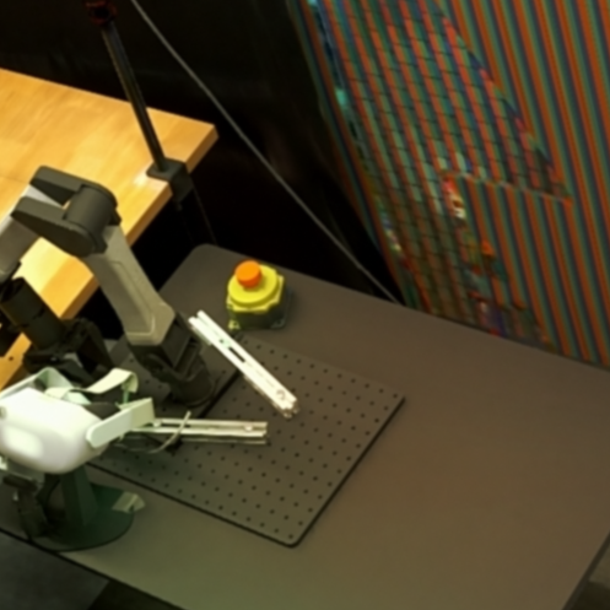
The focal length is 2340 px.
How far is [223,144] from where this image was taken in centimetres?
423.8

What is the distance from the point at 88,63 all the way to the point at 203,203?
36.3cm

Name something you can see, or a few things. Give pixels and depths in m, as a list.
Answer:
- white vr headset [33,432]: 3.281 m
- emergency stop button [255,285]: 3.584 m

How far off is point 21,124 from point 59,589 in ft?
3.11

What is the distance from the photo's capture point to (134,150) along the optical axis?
3951 millimetres

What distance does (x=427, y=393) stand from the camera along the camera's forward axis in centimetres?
344.1

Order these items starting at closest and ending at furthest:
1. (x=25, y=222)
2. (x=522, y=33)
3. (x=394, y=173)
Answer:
(x=25, y=222), (x=522, y=33), (x=394, y=173)

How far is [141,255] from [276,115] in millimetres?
568

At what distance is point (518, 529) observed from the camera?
3.23 meters

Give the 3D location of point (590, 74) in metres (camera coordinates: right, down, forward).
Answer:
(0.455, -0.367, 3.730)

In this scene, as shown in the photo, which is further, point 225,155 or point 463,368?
point 225,155

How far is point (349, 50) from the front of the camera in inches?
157.86

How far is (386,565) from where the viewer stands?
3.25 m

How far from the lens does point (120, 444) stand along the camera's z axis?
3.46 metres

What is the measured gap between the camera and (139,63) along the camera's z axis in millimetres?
4134

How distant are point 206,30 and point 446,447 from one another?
39.86 inches

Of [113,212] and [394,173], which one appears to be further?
[394,173]

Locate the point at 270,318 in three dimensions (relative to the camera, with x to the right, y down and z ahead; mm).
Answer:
(-53, 21, 3593)
